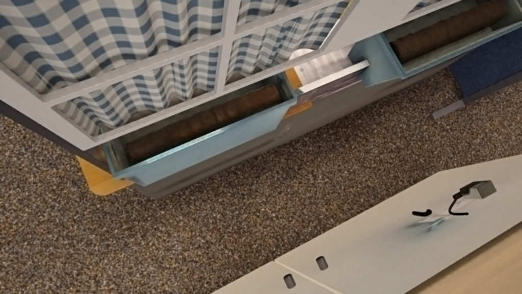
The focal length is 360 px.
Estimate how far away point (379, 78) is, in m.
0.55
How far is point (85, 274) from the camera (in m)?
1.00
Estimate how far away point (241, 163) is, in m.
1.13
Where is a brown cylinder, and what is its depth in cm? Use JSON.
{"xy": [420, 45], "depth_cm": 51.7}
